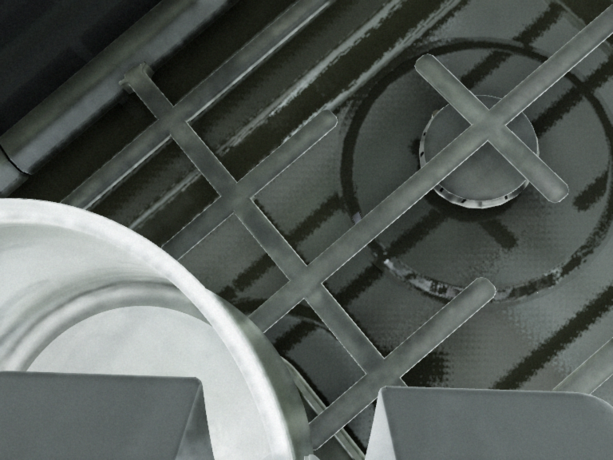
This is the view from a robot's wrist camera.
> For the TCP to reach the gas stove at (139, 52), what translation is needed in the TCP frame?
Roughly 80 millimetres left, 62 millimetres up and 193 millimetres forward.
